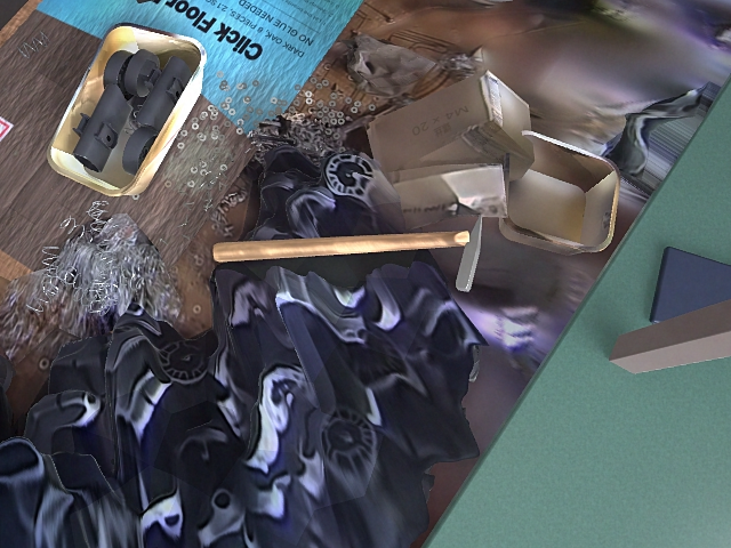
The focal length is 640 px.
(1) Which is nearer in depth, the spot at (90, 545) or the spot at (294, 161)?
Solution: the spot at (90, 545)
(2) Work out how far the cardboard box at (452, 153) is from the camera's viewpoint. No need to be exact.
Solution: about 82 cm
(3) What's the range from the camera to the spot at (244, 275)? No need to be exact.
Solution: about 76 cm
